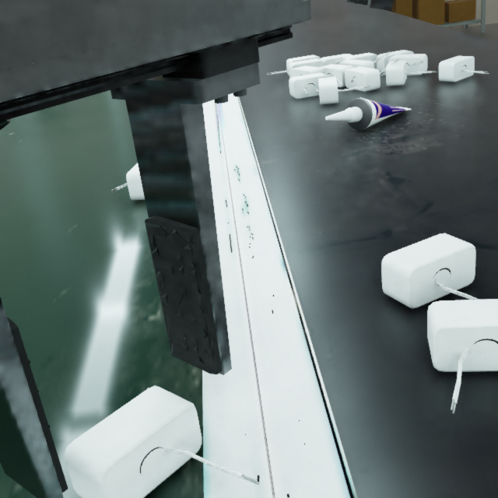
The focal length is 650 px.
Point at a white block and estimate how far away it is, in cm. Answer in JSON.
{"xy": [138, 432], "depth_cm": 19.4}
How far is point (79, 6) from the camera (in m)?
0.135
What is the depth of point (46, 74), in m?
0.132
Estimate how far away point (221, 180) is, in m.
0.460
